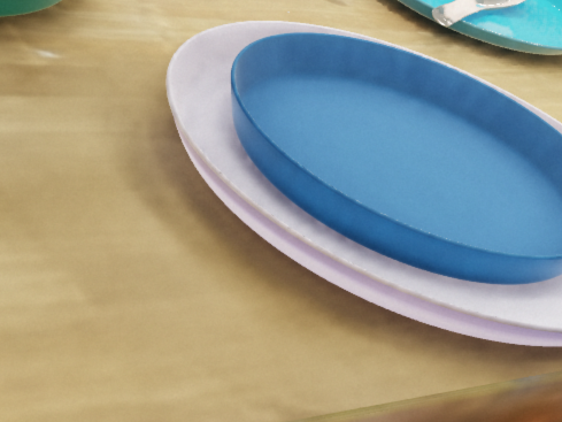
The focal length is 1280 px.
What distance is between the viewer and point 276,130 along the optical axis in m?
0.572

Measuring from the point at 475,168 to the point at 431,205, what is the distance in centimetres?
5.8

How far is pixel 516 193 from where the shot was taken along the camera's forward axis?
0.602 m

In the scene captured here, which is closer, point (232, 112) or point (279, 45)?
point (232, 112)

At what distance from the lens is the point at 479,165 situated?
616 mm

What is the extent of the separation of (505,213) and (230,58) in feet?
0.490

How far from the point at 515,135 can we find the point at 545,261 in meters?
0.143

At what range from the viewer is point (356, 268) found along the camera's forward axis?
458 millimetres

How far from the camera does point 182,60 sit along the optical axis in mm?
566

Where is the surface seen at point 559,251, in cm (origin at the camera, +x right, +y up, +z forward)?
(12.3, -1.8, 56.6)

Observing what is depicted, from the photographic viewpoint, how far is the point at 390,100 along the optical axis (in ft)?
2.116

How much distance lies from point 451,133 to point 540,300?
13.7cm

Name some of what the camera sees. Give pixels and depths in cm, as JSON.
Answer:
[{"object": "blue plate", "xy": [403, 181], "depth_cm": 57.3}]

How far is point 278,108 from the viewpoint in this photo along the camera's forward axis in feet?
1.942

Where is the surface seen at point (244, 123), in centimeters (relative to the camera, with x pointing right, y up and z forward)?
(-1.5, 3.7, 53.3)

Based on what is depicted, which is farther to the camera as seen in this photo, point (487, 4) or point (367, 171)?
point (487, 4)

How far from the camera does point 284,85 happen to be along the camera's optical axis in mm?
616

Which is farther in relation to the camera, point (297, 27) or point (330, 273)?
point (297, 27)
